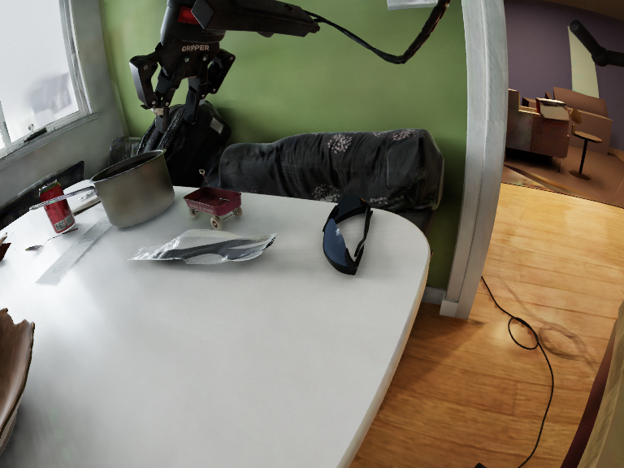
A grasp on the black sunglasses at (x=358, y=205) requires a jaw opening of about five centimetres.
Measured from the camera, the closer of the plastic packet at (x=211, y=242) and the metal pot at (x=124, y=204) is the plastic packet.
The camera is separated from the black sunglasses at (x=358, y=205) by thirty-eight centimetres.
